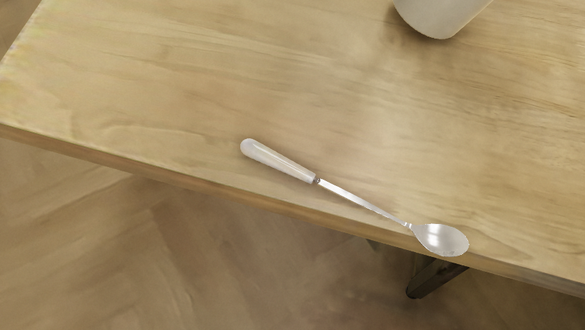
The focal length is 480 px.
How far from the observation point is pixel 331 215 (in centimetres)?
35.2

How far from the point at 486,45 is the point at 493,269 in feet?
0.643

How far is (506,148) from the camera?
1.267ft

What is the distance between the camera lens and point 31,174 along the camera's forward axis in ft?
3.505

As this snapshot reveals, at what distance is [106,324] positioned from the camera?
94.0cm

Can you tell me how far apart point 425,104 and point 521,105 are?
80 mm

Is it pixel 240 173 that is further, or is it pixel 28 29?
pixel 28 29

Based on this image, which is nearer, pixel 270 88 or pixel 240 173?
pixel 240 173

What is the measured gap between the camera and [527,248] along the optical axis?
350 millimetres

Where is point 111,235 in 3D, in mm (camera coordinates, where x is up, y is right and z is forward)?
(-151, -387, 1020)

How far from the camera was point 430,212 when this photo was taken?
14.07 inches

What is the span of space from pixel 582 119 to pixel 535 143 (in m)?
0.051

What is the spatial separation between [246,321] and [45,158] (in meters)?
0.591

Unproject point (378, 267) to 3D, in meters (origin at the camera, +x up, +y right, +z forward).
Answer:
(-0.216, 0.182, 1.033)

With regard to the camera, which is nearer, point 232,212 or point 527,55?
point 527,55

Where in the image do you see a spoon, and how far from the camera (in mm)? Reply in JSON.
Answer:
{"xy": [454, 246], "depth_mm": 340}

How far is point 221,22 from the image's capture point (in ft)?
1.390

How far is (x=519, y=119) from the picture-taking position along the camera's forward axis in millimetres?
400
